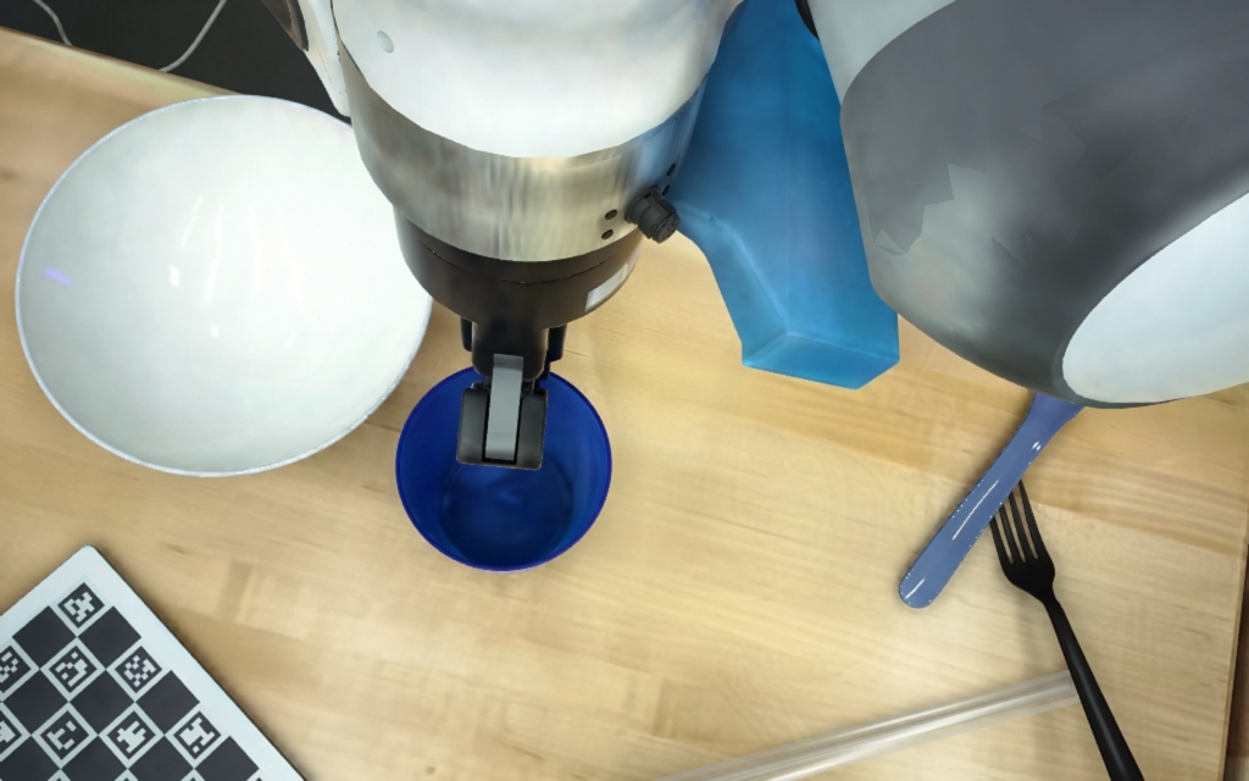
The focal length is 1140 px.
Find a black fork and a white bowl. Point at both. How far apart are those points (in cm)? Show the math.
Black fork: at (1034, 580), depth ≈ 55.4 cm
White bowl: at (284, 330), depth ≈ 55.7 cm
Gap across the image ≈ 38.7 cm
Depth gap = 55.7 - 55.4 = 0.3 cm
Total distance = √(gap across the image² + depth gap²) = √(38.7² + 0.3²) = 38.7 cm
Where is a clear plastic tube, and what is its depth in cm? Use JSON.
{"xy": [1028, 698], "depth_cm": 54.0}
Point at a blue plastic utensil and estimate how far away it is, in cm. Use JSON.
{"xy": [941, 560], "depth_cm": 55.7}
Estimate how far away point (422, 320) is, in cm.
49.5
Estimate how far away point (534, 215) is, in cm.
25.9
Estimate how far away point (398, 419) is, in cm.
55.8
